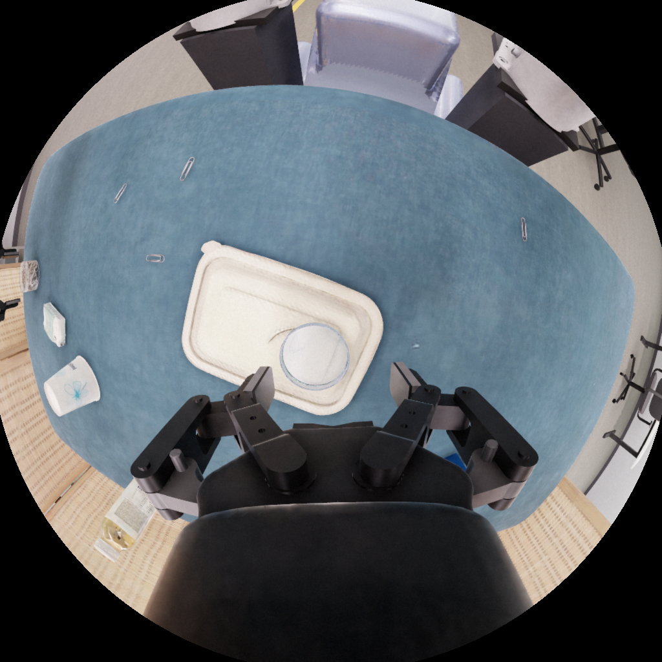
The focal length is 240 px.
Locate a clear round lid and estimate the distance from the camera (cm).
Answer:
(319, 366), 21.0 cm

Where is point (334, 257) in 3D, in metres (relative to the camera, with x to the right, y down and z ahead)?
(0.003, -0.063, 0.195)

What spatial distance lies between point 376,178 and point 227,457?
1.148 feet

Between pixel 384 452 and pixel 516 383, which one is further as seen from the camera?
pixel 516 383

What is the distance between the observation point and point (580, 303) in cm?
20.3

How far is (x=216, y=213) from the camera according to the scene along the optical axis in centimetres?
18.2

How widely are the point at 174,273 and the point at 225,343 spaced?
0.091m

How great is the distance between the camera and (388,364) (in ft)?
0.717

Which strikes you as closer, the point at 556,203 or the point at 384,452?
the point at 384,452

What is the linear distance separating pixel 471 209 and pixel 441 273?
77mm

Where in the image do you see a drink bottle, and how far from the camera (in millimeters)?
(136,503), 202 millimeters

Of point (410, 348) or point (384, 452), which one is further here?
point (410, 348)

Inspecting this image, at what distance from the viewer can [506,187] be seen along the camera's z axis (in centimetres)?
17.3

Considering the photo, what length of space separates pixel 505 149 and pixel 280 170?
16.08 inches

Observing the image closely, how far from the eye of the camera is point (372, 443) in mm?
61

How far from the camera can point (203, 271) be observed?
0.191 m

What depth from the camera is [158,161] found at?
162 mm

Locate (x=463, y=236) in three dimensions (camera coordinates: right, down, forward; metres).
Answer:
(0.128, -0.090, 0.189)

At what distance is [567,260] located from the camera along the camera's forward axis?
0.623 ft
